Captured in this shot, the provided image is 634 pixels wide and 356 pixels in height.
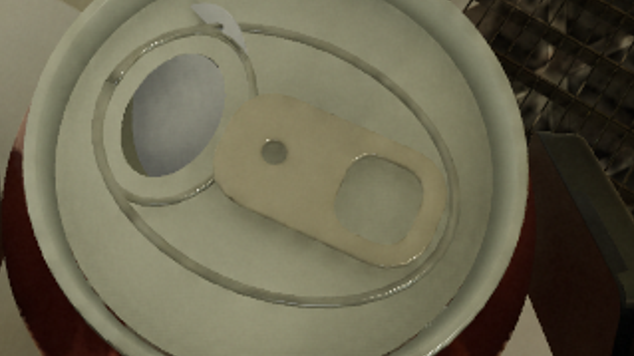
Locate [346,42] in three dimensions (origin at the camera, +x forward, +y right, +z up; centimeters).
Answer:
(12.2, 0.3, 1.6)

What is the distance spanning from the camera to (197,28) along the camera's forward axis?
0.120 metres

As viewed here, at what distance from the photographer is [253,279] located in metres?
0.112

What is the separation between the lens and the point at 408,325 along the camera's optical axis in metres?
0.112

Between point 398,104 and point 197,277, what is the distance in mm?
30

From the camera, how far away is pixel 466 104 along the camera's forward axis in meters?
0.121

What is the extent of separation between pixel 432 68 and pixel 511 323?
30 mm

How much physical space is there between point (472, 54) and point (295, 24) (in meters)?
0.020

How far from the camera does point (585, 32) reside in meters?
1.059

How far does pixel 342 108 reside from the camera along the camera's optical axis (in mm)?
119

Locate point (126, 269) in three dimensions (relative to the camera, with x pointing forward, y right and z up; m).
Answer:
(0.111, -0.020, -0.010)

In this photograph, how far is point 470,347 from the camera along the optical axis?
0.385 ft

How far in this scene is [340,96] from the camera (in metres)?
0.120
